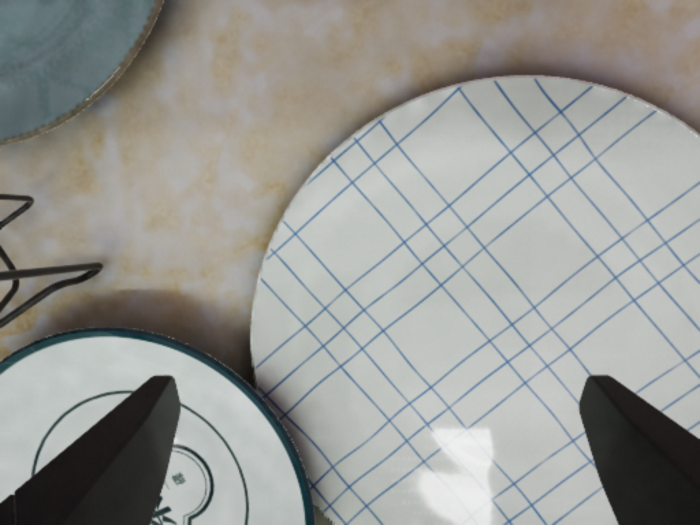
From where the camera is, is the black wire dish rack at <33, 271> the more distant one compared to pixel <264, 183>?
Nope.

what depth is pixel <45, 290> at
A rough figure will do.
25 cm.

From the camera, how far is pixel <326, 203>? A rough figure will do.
24 cm.

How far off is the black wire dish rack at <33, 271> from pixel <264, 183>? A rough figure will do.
11 cm.

